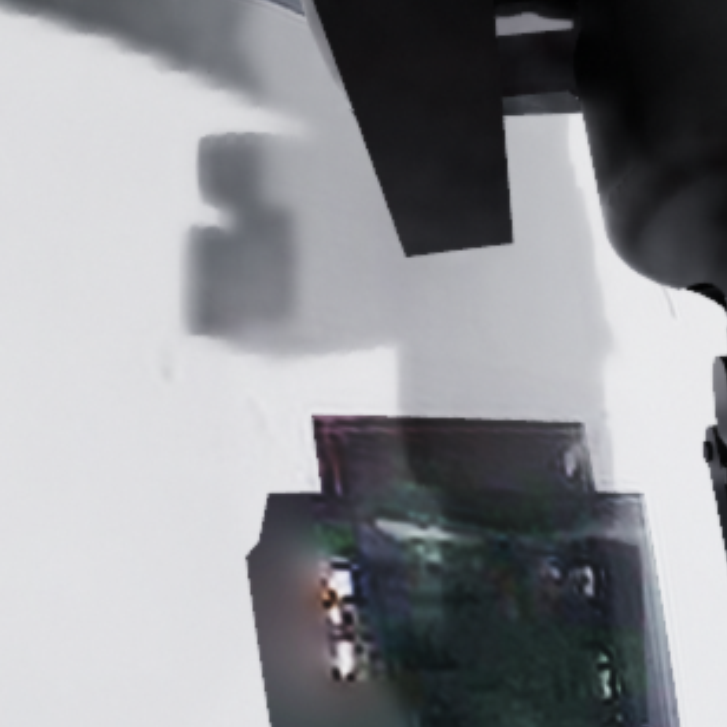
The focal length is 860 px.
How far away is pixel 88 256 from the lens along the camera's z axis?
0.173 m

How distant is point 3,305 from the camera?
159 millimetres

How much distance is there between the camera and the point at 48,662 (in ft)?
0.463

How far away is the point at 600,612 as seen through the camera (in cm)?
22.9

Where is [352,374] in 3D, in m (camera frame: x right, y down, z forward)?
(-0.002, 0.002, 0.204)

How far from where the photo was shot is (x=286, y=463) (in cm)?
18.5

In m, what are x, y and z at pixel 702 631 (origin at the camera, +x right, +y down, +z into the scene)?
(0.111, 0.086, 0.256)

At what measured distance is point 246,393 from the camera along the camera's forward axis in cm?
18.5

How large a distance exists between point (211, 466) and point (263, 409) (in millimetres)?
19

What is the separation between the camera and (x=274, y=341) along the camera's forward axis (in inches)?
7.63

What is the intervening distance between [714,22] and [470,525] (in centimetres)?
13.4

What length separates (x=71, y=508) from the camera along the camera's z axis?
0.154 metres

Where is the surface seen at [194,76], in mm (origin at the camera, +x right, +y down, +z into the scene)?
(-42, -71, 204)

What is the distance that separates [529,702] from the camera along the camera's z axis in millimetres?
203

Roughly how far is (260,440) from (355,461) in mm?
24

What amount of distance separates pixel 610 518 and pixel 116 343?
0.151 m
